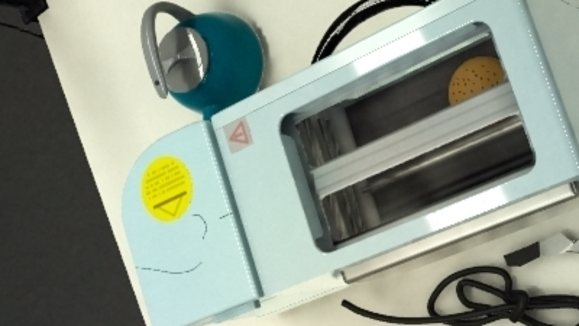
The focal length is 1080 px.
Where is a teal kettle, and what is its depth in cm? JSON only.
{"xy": [233, 86], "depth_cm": 118.2}
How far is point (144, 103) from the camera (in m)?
1.304
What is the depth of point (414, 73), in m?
1.064
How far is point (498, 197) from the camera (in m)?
0.851
